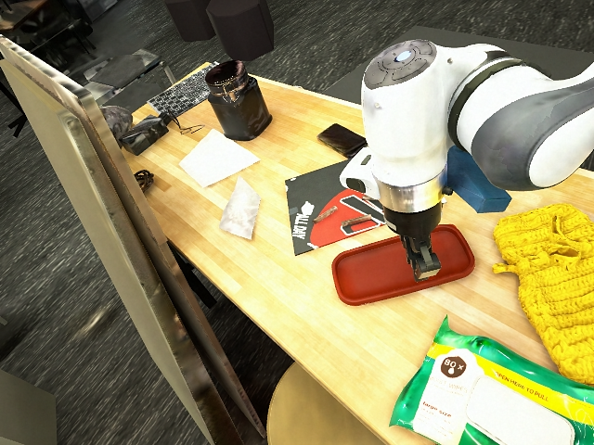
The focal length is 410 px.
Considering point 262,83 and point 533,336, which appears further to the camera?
point 262,83

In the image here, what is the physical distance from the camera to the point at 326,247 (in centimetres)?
79.4

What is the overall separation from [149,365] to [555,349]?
177.8 centimetres

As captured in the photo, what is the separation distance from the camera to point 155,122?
4.020ft

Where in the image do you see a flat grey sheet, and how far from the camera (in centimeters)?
(242, 204), 93.8 centimeters

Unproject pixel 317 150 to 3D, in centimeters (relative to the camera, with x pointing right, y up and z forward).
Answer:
(5.1, 17.6, 100.1)

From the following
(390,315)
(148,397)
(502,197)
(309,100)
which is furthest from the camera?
(148,397)

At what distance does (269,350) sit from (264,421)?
28.9 centimetres

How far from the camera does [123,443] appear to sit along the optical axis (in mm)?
1686

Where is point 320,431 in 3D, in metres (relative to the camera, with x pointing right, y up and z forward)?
(0.048, -0.426, 0.830)

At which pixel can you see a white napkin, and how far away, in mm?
(216,147), 1128 mm

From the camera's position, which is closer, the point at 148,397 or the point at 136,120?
the point at 136,120

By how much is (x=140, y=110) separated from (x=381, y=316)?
1.156 m

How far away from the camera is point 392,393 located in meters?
0.586

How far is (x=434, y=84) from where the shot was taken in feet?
1.252

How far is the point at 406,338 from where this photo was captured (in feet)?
2.073

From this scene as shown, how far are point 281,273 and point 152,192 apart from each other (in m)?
0.493

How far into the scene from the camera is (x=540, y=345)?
57.3 centimetres

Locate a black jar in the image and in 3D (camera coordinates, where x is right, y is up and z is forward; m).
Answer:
[227,82], at (-0.170, 0.344, 1.005)

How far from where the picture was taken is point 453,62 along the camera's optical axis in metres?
0.392
